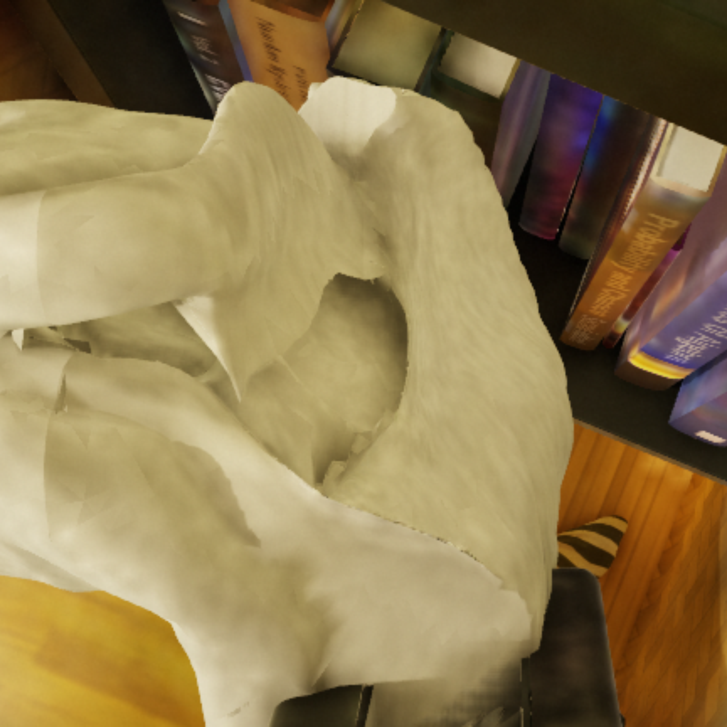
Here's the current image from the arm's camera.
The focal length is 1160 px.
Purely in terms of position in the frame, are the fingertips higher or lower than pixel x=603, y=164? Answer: The fingertips are lower in the frame.
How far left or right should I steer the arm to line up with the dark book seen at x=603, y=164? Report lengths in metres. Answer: Estimate: 0.043 metres to the right.
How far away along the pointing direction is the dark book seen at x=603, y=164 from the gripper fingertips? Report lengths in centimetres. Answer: Estimated 32.8 centimetres.
